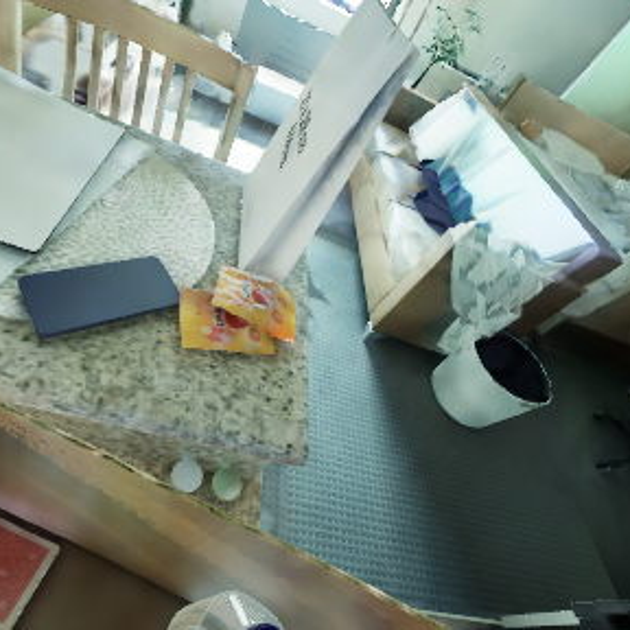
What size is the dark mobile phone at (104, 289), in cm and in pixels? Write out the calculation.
Actual span ≈ 14.8 cm
Opposite edges: (26, 309), (170, 274)
Apparent span = √((170 - 26)² + (309 - 274)²) = 148 px
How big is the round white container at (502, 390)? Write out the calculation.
Actual span ≈ 48.8 cm
Opposite edges: (452, 417), (529, 352)
Apparent span = √((529 - 452)² + (417 - 352)²) = 101 px
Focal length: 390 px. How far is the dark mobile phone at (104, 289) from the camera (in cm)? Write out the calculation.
Distance from the camera = focal length · actual span / apparent span = 390 · 14.8 / 148 = 39.0 cm
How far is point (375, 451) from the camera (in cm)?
160.8
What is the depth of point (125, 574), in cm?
37.1
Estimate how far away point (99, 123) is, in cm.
58.5
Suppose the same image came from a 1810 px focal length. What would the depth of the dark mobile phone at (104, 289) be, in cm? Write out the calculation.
Distance from the camera = focal length · actual span / apparent span = 1810 · 14.8 / 148 = 181.0 cm
